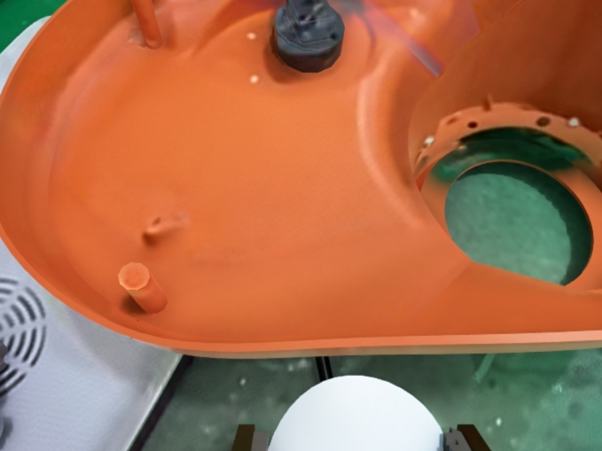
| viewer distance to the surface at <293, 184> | 18.7 cm |
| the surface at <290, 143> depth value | 19.8 cm |
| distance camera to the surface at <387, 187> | 19.1 cm |
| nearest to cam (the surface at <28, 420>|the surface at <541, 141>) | the surface at <28, 420> |
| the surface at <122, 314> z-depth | 15.0 cm |
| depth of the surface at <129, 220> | 17.3 cm |
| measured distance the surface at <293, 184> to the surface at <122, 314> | 8.1 cm |
